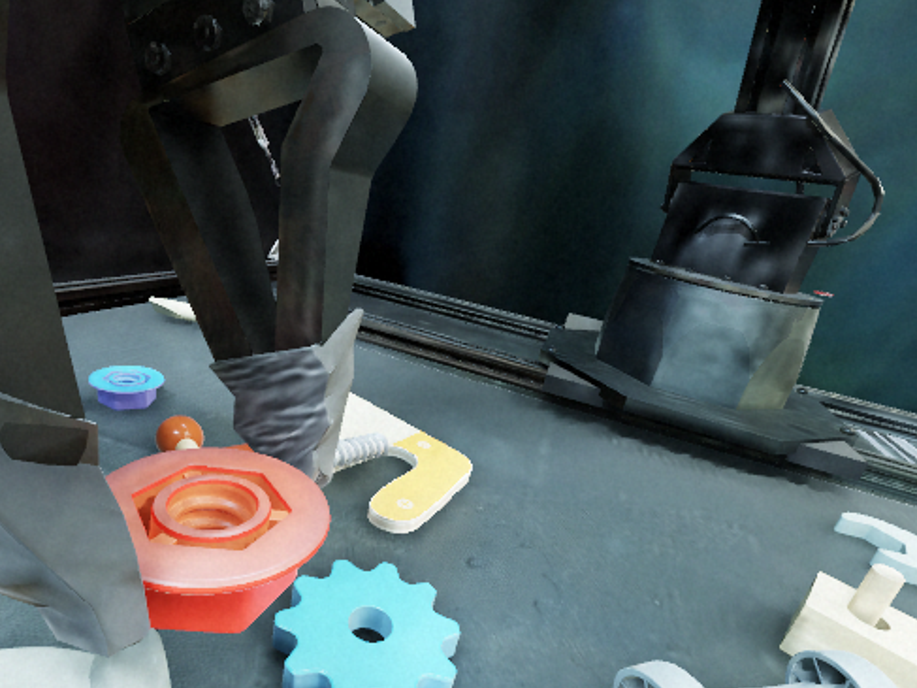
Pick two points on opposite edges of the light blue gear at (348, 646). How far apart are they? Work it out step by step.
Physical size ≈ 5.4 cm
Opposite edges: (271, 643), (455, 651)
Size in pixels = √((455 − 271)² + (651 − 643)²) = 184 px
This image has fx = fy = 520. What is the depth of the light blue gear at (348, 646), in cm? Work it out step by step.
Depth = focal length × physical size ÷ size in pixels = 520 × 5.4 ÷ 184 = 15.3 cm
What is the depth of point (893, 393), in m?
0.499
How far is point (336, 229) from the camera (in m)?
0.085
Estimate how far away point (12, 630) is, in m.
0.139
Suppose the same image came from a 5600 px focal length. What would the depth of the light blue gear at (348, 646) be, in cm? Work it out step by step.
Depth = focal length × physical size ÷ size in pixels = 5600 × 5.4 ÷ 184 = 164.3 cm
